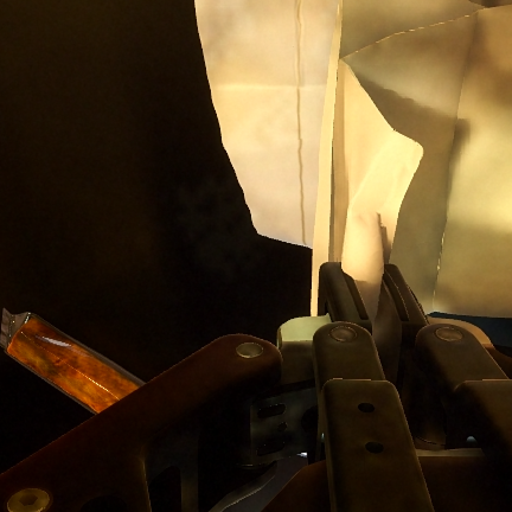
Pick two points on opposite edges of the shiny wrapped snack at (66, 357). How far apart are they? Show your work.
Physical size ≈ 3.3 cm
Edges: (49, 383), (78, 340)
Apparent size = √((78 - 49)² + (383 - 340)²) = 52 px
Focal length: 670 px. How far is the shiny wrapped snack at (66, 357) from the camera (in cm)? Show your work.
Depth = focal length · physical size / apparent size = 670 · 3.3 / 52 = 42.5 cm
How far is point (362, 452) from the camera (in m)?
0.088
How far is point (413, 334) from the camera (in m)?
0.136
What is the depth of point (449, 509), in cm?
8.8
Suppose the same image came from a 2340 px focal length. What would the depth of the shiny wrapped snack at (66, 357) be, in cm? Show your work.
Depth = focal length · physical size / apparent size = 2340 · 3.3 / 52 = 148.5 cm
